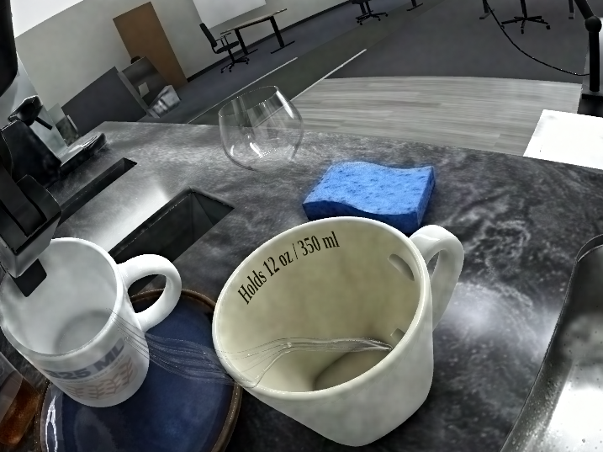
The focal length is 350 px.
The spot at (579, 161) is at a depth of 42.1 cm.
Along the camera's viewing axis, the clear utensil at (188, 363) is 10.3 cm out.
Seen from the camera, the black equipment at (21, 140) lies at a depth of 87.4 cm.
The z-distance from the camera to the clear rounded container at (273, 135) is 42.2 cm.
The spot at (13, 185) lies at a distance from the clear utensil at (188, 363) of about 9.3 cm.
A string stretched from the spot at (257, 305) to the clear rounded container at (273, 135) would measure 28.6 cm.
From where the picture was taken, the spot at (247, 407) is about 22.6 cm away.
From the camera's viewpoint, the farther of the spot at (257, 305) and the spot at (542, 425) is the spot at (542, 425).
